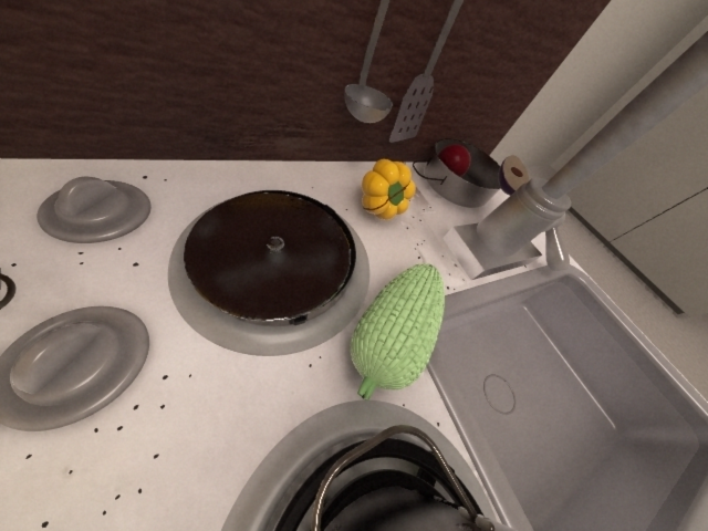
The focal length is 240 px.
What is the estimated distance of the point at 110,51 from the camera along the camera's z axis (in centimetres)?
13.3

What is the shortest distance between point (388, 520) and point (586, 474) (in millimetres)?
258

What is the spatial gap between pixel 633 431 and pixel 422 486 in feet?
0.90

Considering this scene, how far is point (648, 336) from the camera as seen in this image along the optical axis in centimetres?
101.0

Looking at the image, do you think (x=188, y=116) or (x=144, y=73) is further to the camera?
(x=188, y=116)

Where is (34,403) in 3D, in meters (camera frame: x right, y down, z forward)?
(-0.129, 0.056, 0.096)

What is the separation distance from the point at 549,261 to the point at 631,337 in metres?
0.10

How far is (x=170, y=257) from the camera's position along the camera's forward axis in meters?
0.14

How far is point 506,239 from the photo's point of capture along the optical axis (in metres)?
0.20

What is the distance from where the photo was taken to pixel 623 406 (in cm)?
23.0

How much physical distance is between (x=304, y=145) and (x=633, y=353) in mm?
361

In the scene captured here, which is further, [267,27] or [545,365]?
[545,365]

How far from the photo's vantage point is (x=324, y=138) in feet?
0.73

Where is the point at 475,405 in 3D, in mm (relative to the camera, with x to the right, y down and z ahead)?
(109, 126, 213)

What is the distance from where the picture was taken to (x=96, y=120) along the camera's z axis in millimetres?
155

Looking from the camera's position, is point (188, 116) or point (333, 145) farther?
point (333, 145)

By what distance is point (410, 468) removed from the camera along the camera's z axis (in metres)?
0.12
